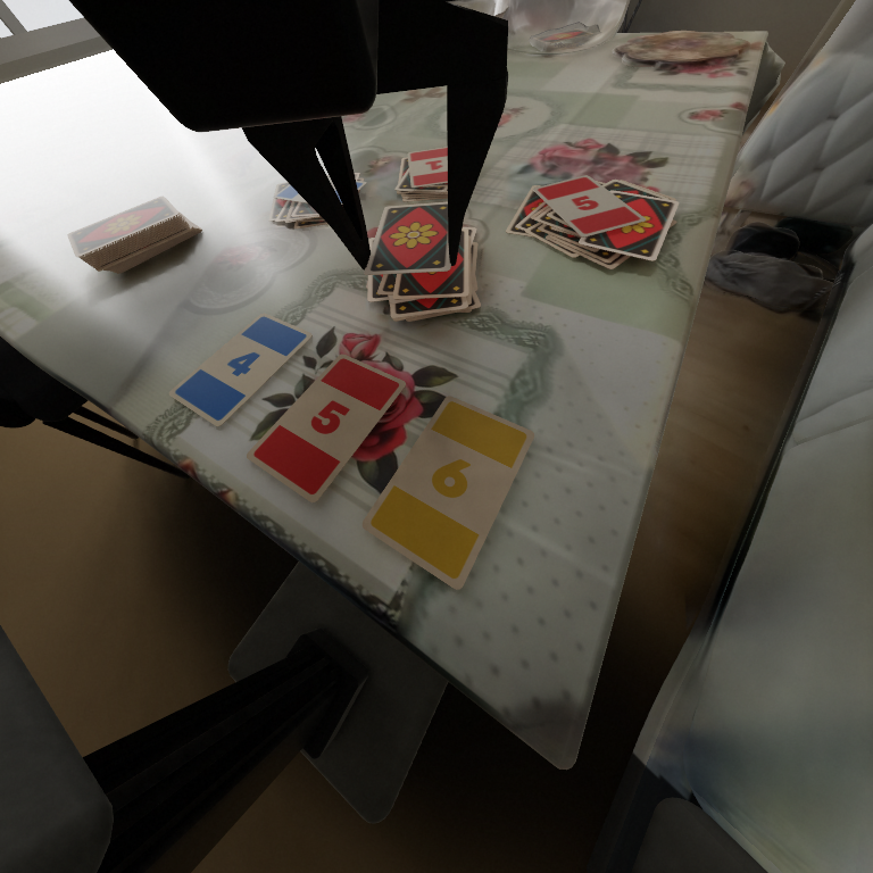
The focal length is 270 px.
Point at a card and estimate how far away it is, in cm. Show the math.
Location: (489, 451)
Edge pixels: (410, 559), (484, 410)
Size in pixels = sqrt((484 - 410)^2 + (559 - 410)^2) = 166 px
Physical size: about 8.5 cm
Distance from the camera = focal length * physical size / size in pixels = 270 * 8.5 / 166 = 13.8 cm
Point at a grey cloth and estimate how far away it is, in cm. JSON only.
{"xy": [739, 275], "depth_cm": 121.0}
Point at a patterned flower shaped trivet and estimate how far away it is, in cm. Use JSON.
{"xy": [687, 56], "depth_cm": 38.2}
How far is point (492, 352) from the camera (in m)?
0.172
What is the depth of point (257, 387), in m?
0.173
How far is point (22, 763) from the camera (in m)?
0.113
